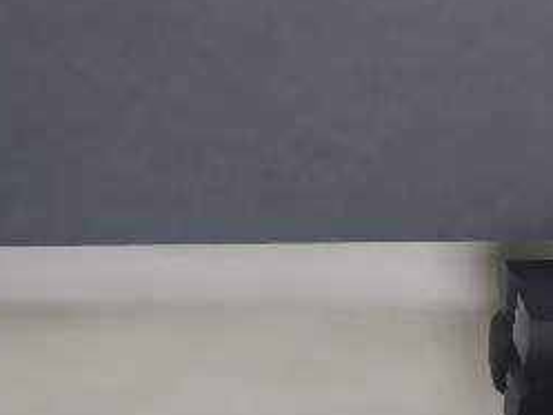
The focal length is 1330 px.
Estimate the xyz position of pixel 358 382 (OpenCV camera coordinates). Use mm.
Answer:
(12, 25, 191)

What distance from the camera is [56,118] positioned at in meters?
0.157

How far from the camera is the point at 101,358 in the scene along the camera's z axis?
18.8cm

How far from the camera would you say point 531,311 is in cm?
15.8

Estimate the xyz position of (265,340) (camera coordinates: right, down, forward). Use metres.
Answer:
(-0.002, 0.019, 0.188)

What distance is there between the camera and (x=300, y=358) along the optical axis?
0.189 meters

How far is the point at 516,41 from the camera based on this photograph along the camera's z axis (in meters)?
0.159

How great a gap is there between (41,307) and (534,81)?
0.074m

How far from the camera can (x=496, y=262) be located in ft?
0.604

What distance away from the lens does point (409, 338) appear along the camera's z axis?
18.8cm

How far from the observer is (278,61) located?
0.515ft

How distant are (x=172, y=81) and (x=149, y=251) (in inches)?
1.30

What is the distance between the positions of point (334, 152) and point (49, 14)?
0.038 meters

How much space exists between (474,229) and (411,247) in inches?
0.63

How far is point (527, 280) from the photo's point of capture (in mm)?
164

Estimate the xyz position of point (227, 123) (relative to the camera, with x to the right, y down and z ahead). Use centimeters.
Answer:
(-0.6, -1.0, 15.9)
